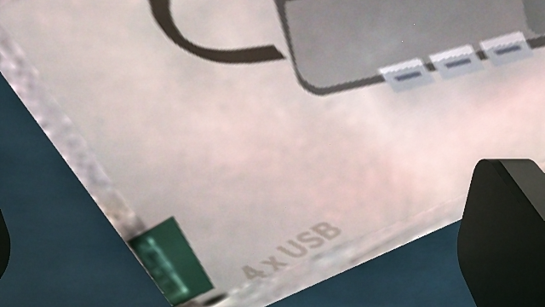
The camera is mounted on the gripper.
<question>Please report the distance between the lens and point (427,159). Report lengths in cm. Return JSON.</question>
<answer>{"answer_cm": 13.0}</answer>
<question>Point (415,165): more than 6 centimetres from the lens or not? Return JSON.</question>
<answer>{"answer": true}</answer>
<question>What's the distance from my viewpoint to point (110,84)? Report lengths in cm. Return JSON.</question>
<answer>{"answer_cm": 11.8}</answer>
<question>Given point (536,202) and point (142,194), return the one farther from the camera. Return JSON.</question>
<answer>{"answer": "point (142,194)"}</answer>
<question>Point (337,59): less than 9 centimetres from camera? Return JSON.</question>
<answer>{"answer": false}</answer>
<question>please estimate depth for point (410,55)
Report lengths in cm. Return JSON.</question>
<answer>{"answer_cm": 11.9}</answer>
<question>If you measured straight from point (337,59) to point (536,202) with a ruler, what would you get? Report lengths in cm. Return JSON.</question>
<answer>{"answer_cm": 6.3}</answer>
